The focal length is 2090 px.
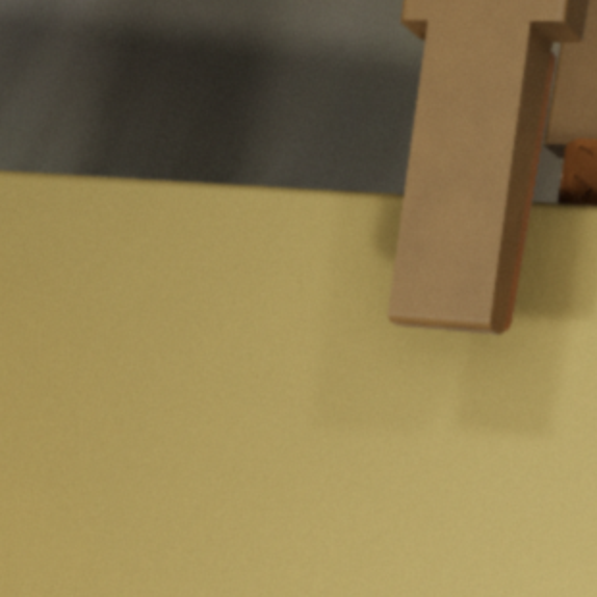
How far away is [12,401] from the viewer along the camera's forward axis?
296 millimetres

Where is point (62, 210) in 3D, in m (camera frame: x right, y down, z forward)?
(-0.034, -0.012, 0.300)

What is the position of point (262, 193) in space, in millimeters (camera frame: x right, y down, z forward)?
(-5, -14, 284)

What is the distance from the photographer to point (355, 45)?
1.954ft

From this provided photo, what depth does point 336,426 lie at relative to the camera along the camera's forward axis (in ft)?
0.886

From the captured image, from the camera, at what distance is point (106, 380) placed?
28.9 cm

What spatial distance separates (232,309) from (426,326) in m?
0.044

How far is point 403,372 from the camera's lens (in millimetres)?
267

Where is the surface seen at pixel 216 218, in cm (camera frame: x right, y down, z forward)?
(-1.1, -1.1, 28.6)

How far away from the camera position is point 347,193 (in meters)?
0.277

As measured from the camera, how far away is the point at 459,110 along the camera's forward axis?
24.6 centimetres

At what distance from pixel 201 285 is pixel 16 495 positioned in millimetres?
40

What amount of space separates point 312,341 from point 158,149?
0.327 m

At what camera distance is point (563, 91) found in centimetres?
29.3

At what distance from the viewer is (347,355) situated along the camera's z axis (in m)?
0.272
